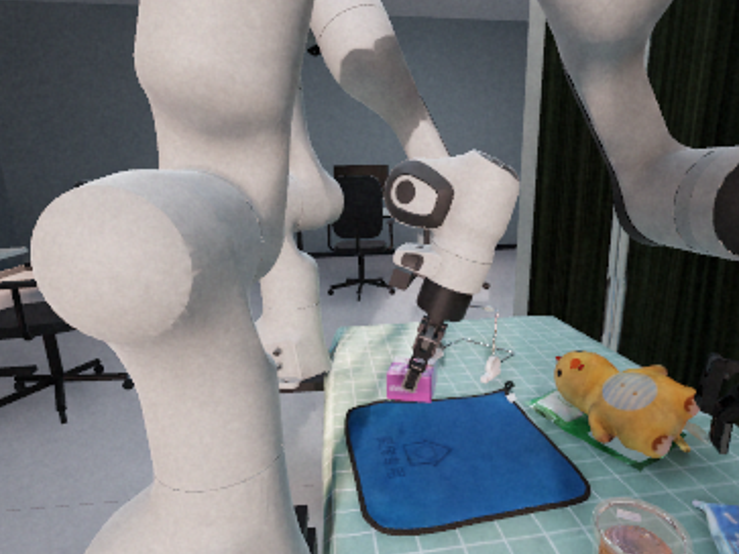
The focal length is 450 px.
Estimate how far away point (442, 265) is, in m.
0.604
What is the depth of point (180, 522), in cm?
36.7
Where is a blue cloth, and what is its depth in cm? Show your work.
Location: (393, 438)
Opposite edges: (354, 476), (549, 438)
Size in pixels = √((549 − 354)² + (476 − 438)²) = 199 px
Real size ≈ 29.7 cm
Distance from the camera = focal length × real size / size in pixels = 450 × 29.7 / 199 = 67.2 cm
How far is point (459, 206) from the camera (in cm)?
58.4
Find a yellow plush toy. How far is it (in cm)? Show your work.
Location: (642, 420)
Opposite edges: (624, 445), (638, 369)
Size in pixels = √((638 − 624)² + (445 − 369)²) = 77 px
Real size ≈ 11.4 cm
Distance from the camera = focal length × real size / size in pixels = 450 × 11.4 / 77 = 66.6 cm
